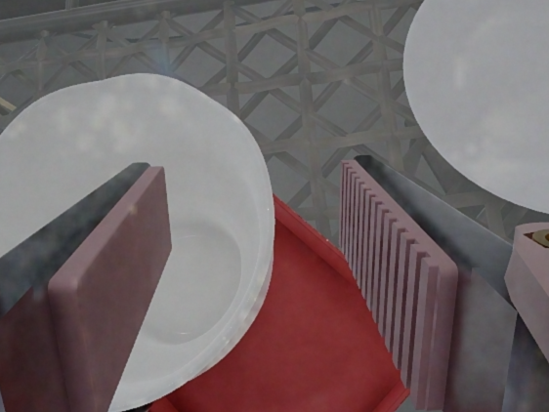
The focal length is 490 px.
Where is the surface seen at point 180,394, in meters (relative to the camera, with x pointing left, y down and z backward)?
(0.042, 0.085, -0.218)

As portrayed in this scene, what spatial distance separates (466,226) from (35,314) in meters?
0.051

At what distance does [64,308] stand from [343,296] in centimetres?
18.1

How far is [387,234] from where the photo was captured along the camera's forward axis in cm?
7.0

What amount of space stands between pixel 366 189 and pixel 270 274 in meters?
0.086

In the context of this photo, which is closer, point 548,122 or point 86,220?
point 86,220

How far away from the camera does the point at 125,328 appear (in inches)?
2.72

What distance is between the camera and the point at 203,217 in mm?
228

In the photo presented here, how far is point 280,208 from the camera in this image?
0.731ft

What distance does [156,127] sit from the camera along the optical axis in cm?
18.4

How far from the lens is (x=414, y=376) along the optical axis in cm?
5.9

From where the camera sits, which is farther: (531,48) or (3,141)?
(531,48)

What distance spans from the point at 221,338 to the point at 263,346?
0.093 metres

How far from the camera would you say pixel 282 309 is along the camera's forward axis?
0.224 metres

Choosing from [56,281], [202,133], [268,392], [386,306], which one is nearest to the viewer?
[56,281]

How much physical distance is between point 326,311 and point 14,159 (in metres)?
0.140

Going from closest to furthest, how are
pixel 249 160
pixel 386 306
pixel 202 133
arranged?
pixel 386 306, pixel 249 160, pixel 202 133

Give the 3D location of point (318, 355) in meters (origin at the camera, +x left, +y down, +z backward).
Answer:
(-0.020, 0.066, -0.215)

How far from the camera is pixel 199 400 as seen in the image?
216 mm

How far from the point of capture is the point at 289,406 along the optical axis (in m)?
0.209

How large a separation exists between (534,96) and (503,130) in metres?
0.024

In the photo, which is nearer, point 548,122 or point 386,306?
point 386,306

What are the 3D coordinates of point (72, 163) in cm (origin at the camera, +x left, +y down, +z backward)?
(7.8, -1.6, -19.0)
